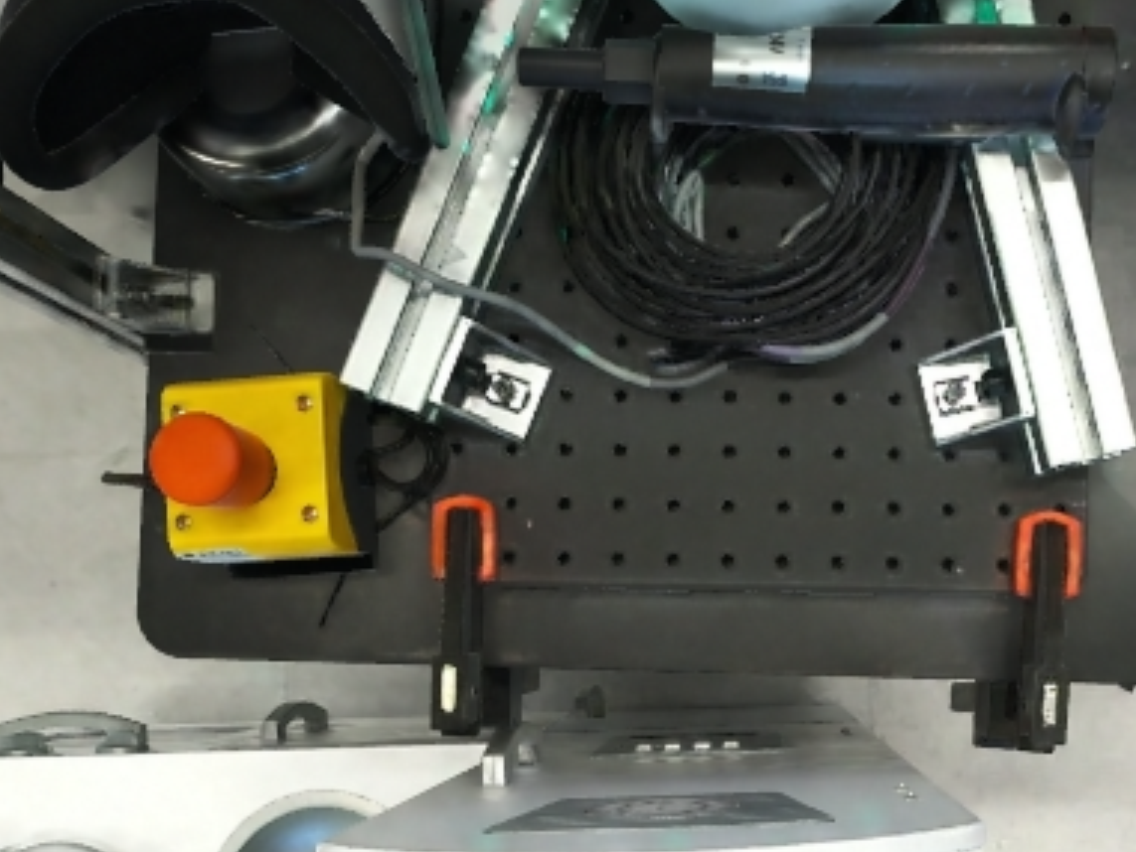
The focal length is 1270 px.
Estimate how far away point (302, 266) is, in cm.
60.5
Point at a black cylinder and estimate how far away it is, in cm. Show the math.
Location: (928, 70)
Edge pixels: (603, 92), (1111, 92)
Apparent size = 1111 - 603 = 508 px
Physical size ≈ 20.8 cm
Depth = focal length · physical size / apparent size = 1270 · 20.8 / 508 = 52.0 cm
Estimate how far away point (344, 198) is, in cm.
59.2
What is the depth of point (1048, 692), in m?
0.545
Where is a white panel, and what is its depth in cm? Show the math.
Location: (866, 793)
Edge pixels: (406, 801), (956, 801)
Apparent size = 956 - 406 = 550 px
Physical size ≈ 25.8 cm
Depth = focal length · physical size / apparent size = 1270 · 25.8 / 550 = 59.6 cm
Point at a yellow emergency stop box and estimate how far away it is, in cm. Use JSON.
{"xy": [299, 501], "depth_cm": 53.9}
